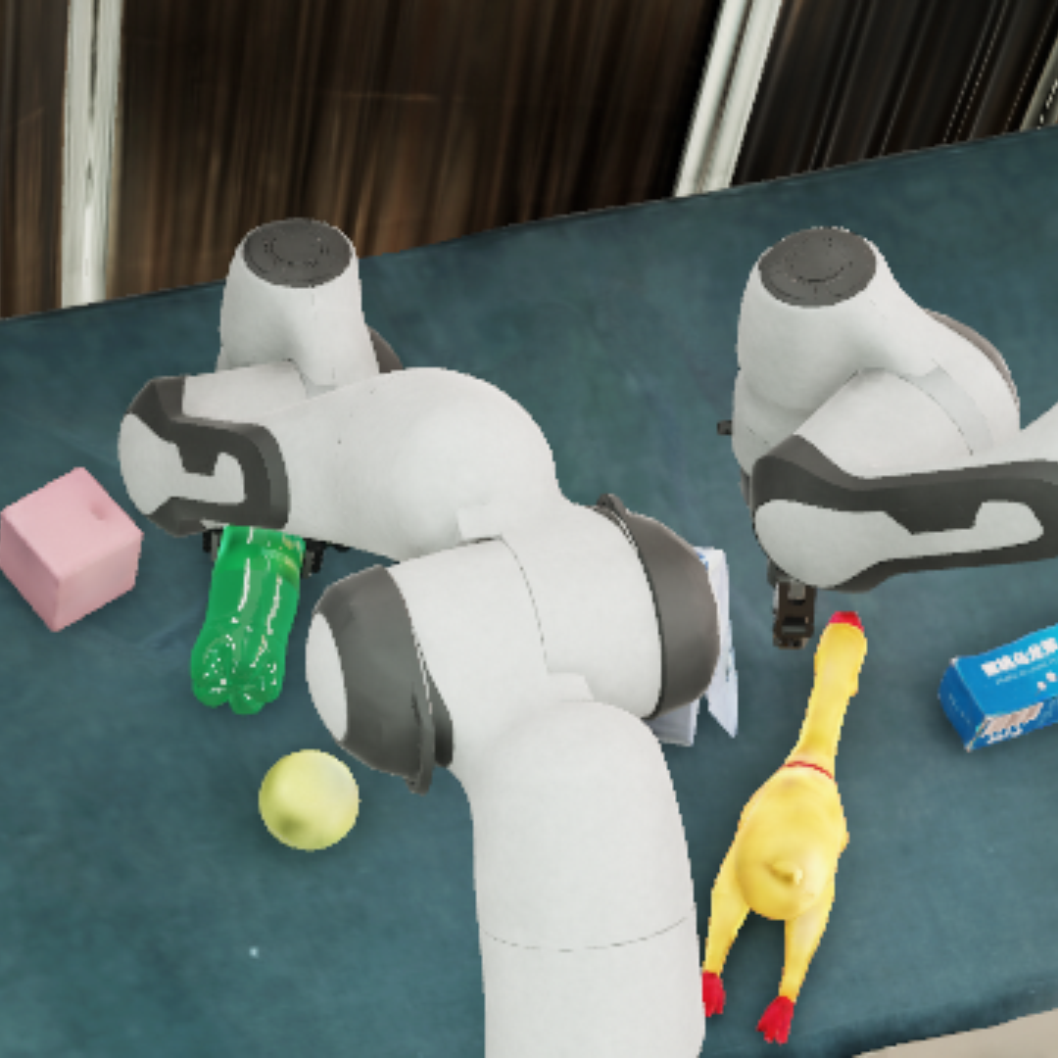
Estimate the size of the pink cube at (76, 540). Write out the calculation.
True size ≈ 9.8 cm
Endpoints: (17, 589), (120, 505)
Size in pixels = √((120 - 17)² + (589 - 505)²) = 133 px
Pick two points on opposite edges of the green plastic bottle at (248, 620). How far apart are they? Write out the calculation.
True size ≈ 5.9 cm
Endpoints: (205, 612), (290, 628)
Size in pixels = √((290 - 205)² + (628 - 612)²) = 86 px
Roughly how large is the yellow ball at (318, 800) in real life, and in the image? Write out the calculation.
True size ≈ 6.6 cm
Endpoints: (259, 800), (358, 800)
Size in pixels = 358 - 259 = 99 px
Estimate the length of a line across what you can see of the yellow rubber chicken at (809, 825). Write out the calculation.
True size ≈ 7.1 cm
Endpoints: (746, 804), (845, 838)
Size in pixels = √((845 - 746)² + (838 - 804)²) = 105 px
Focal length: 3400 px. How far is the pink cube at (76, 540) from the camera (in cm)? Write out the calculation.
Distance from the camera = focal length × true size / size in pixels = 3400 × 9.8 / 133 = 250.5 cm
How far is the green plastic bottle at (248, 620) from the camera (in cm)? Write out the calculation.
Distance from the camera = focal length × true size / size in pixels = 3400 × 5.9 / 86 = 233.3 cm
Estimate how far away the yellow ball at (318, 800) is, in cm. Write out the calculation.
Distance from the camera = focal length × true size / size in pixels = 3400 × 6.6 / 99 = 226.7 cm
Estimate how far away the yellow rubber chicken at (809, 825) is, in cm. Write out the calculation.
Distance from the camera = focal length × true size / size in pixels = 3400 × 7.1 / 105 = 229.9 cm
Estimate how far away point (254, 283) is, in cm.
211.9
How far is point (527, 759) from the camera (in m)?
1.682
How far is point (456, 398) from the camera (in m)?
1.805
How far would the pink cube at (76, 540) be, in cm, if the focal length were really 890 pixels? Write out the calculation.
Distance from the camera = focal length × true size / size in pixels = 890 × 9.8 / 133 = 65.6 cm
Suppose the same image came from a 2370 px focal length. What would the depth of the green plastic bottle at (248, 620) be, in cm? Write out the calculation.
Distance from the camera = focal length × true size / size in pixels = 2370 × 5.9 / 86 = 162.6 cm
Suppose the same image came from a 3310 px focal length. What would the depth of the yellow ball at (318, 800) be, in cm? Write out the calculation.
Distance from the camera = focal length × true size / size in pixels = 3310 × 6.6 / 99 = 220.7 cm
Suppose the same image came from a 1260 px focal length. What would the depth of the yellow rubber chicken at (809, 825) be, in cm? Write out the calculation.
Distance from the camera = focal length × true size / size in pixels = 1260 × 7.1 / 105 = 85.2 cm
